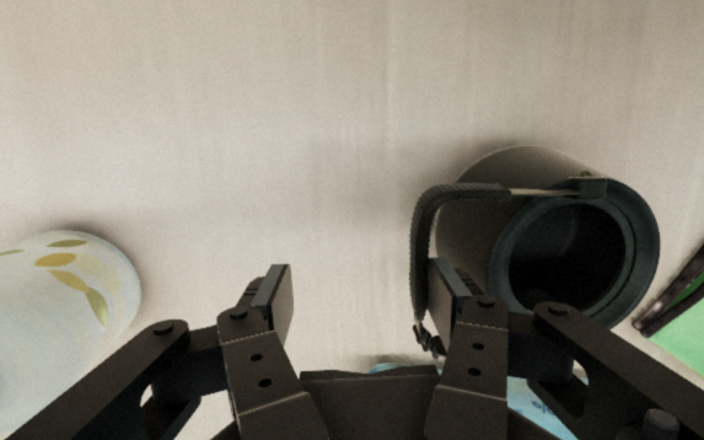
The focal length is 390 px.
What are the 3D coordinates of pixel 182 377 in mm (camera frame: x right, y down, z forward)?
(-45, 42, 102)

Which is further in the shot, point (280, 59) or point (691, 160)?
point (691, 160)

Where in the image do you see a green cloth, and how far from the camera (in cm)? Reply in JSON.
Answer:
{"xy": [680, 332], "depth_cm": 23.9}

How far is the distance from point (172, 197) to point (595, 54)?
0.770 feet

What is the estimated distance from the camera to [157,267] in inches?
8.47

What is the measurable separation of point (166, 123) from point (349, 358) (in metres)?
0.168

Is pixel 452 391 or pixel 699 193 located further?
pixel 699 193

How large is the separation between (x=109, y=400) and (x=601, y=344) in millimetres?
108

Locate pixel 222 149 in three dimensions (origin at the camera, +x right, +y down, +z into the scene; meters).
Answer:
(-0.066, -0.036, 0.201)

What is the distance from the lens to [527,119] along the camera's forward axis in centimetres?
20.8

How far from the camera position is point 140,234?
21.0 centimetres

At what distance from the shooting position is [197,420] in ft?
0.801

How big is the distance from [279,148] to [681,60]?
8.72 inches

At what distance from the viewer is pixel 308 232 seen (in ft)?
0.709

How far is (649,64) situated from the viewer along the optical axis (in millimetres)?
204

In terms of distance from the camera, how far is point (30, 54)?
18.4 centimetres

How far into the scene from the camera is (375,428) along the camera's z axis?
0.227ft

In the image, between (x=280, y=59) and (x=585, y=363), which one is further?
(x=280, y=59)
